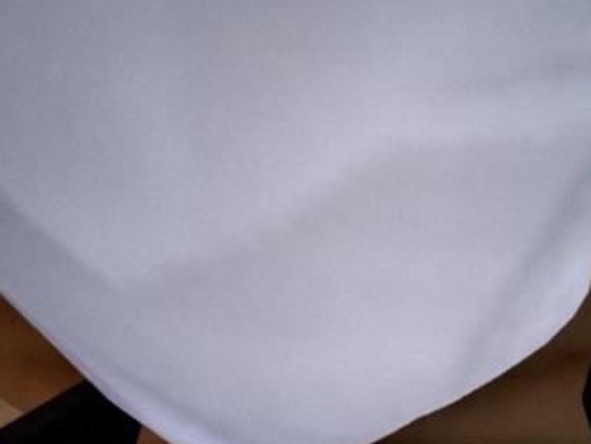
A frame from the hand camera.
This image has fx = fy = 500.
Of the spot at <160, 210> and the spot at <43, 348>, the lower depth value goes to the spot at <160, 210>.
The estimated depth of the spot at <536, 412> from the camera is 13.4 centimeters.
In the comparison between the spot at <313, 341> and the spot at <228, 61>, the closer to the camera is the spot at <228, 61>.
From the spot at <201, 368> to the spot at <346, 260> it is 3.4 centimeters.
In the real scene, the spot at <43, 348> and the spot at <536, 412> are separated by 12.6 centimeters, point to point.
